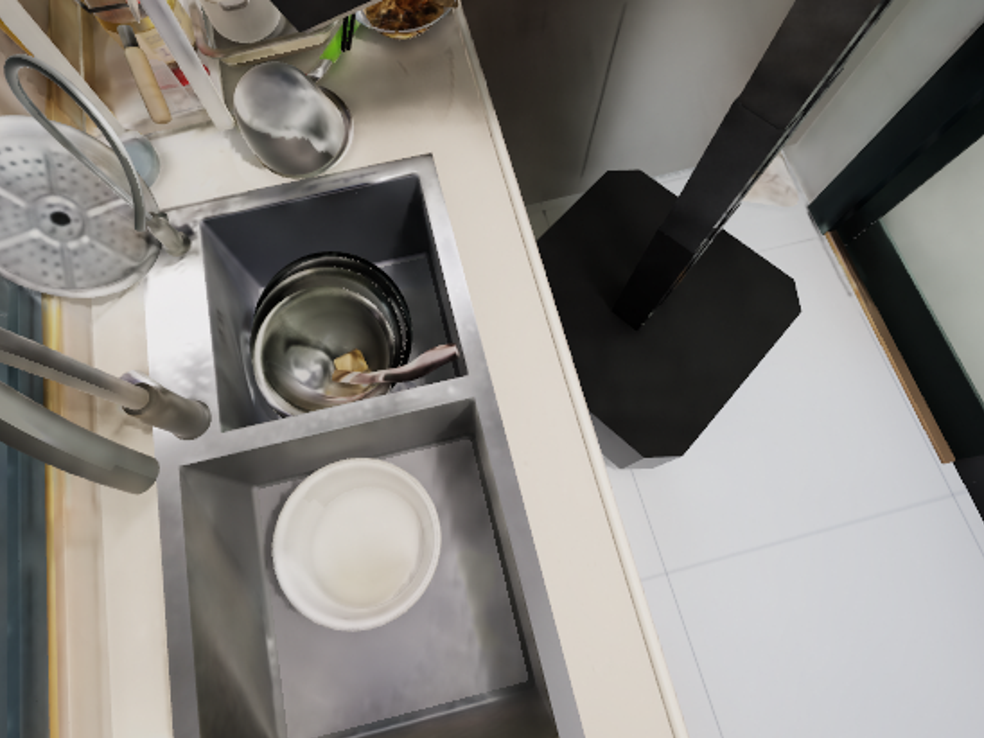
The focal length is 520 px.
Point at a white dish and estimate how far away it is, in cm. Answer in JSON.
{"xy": [327, 528], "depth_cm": 77.7}
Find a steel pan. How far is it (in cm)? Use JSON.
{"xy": [291, 123], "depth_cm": 65.4}
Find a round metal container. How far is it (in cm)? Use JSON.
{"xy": [318, 275], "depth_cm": 74.8}
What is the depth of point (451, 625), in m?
0.746
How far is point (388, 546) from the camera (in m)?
0.772
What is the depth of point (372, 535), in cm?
77.7
